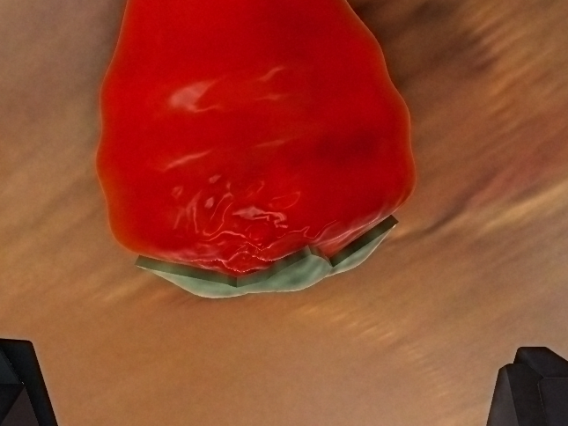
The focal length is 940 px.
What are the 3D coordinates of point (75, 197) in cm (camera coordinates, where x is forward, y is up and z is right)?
(15.7, 0.3, -3.5)

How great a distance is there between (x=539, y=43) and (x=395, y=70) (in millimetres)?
21

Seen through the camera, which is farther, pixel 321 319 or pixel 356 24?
pixel 321 319

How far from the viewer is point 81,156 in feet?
0.495

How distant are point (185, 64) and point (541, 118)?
0.215 ft

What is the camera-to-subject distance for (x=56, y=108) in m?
0.144

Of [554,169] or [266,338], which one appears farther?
[266,338]

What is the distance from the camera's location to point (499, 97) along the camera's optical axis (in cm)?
14.2

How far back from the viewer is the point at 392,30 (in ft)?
0.438

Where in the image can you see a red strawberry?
[254,187]

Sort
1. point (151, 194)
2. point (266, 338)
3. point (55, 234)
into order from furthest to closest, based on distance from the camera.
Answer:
point (266, 338), point (55, 234), point (151, 194)

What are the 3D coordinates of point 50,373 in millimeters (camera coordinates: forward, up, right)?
(192, -32, -47)

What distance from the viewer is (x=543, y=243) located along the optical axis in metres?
0.164

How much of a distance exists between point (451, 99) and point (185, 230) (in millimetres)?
56

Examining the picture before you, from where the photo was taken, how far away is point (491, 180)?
15.4 cm

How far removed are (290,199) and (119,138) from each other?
0.071 ft

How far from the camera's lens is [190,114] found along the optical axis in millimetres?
102

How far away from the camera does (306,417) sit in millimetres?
203
